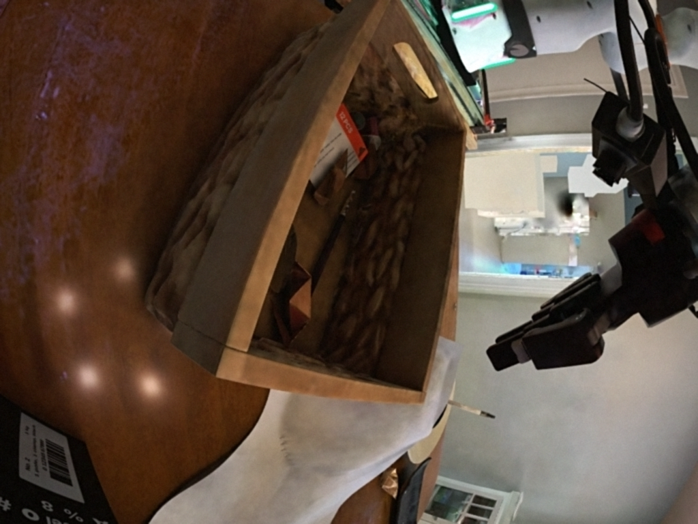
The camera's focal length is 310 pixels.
Q: How far is it from the folded angular block @ [302, 294] over to the black curved tray @ [412, 499]?
(a) 0.074 metres
(b) 0.145 metres
(c) 0.564 metres
(d) 0.287 metres
A: (c)
Q: How far is it from the point at [636, 104] over to the point at [75, 78]?
(a) 0.544 metres
(b) 0.275 metres
A: (b)
Q: How far is it from the point at [207, 299] over to the point at [263, 484]?
(a) 0.489 metres
(b) 0.113 metres
(c) 0.235 metres
A: (c)
Q: How far is it from the point at [425, 356] over to the point at [455, 272]?
(a) 0.265 metres
(b) 0.160 metres
(c) 0.440 metres
A: (c)
Q: Compare the depth of the point at [636, 104] and the black curved tray @ [412, 499]; which is closer to the camera?
(a) the black curved tray @ [412, 499]
(b) the point at [636, 104]
A: (b)
